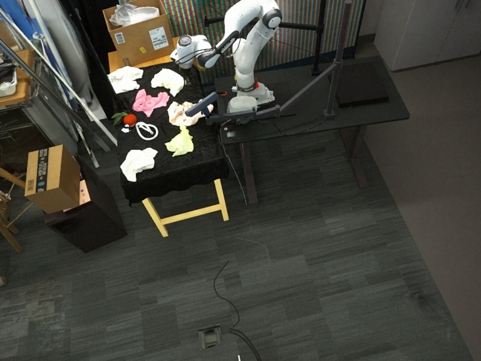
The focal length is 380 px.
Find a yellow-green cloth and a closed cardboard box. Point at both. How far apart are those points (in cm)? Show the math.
Yellow-green cloth: pixel (179, 145), depth ~ 221.2 cm
Closed cardboard box: pixel (60, 177), depth ~ 231.9 cm
Difference across the image ~ 77.2 cm
Depth difference = 231.9 - 221.2 = 10.7 cm
Straight-line distance = sqrt(difference across the image**2 + depth difference**2) = sqrt(77.2**2 + 10.7**2) = 77.9 cm
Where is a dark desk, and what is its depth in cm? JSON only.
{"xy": [289, 86], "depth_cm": 259.6}
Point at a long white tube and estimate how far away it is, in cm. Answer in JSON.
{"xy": [102, 126], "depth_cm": 319.8}
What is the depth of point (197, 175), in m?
2.270
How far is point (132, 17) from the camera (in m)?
2.471
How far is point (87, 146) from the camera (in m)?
3.275
